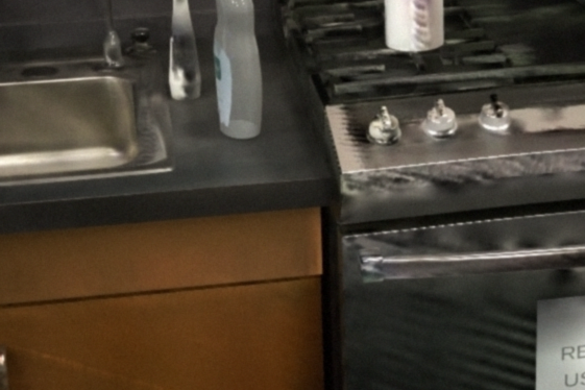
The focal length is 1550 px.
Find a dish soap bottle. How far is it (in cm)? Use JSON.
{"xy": [237, 124], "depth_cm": 203.0}
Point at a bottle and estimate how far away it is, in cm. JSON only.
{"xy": [187, 56], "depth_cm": 217.0}
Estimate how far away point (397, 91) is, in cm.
203.0
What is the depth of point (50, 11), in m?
2.41
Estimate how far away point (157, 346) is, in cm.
197.6
